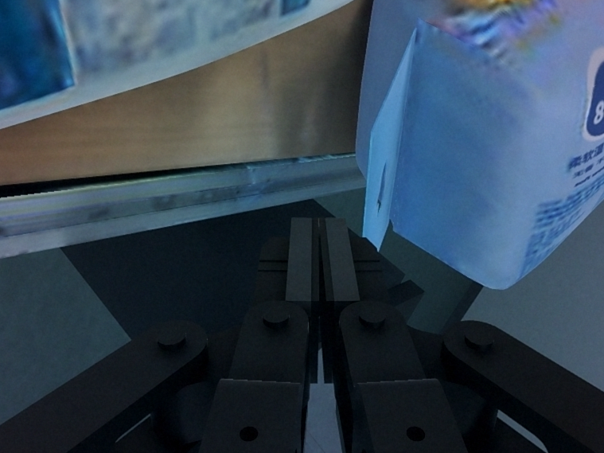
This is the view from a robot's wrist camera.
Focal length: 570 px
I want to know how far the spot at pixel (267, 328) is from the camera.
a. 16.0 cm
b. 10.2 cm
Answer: b.
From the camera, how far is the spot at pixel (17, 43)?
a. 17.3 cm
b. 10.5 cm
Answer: b.
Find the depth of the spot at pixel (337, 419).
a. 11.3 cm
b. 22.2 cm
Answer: a.
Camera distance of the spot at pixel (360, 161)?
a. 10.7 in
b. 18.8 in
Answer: a.
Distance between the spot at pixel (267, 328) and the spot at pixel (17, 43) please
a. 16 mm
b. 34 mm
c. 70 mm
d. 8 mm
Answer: c.
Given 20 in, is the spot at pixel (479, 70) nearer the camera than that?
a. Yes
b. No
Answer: a.
